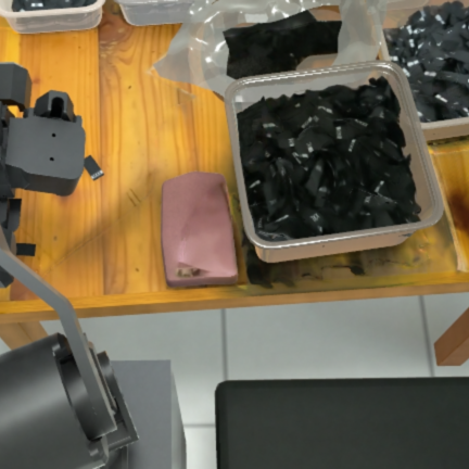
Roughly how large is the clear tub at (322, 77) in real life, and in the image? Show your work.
Physical size ~ 16.8 cm
Opposite edges: (235, 174), (426, 144)
Size in the image = sqrt((426 - 235)**2 + (174 - 144)**2) = 193 px
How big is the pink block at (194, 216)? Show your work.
Physical size ~ 10.9 cm
Opposite edges: (189, 172), (202, 284)
Size in the image = sqrt((202 - 189)**2 + (284 - 172)**2) = 113 px
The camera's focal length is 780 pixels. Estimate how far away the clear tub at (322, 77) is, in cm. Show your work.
Depth = focal length * physical size / size in the image = 780 * 16.8 / 193 = 67.9 cm
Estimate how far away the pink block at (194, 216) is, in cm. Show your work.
Depth = focal length * physical size / size in the image = 780 * 10.9 / 113 = 75.2 cm
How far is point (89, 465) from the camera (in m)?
0.304
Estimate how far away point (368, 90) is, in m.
0.731
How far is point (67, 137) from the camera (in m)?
0.580
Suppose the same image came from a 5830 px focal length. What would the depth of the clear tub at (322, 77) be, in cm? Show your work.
Depth = focal length * physical size / size in the image = 5830 * 16.8 / 193 = 507.5 cm
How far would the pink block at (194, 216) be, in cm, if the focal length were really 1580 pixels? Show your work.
Depth = focal length * physical size / size in the image = 1580 * 10.9 / 113 = 152.4 cm
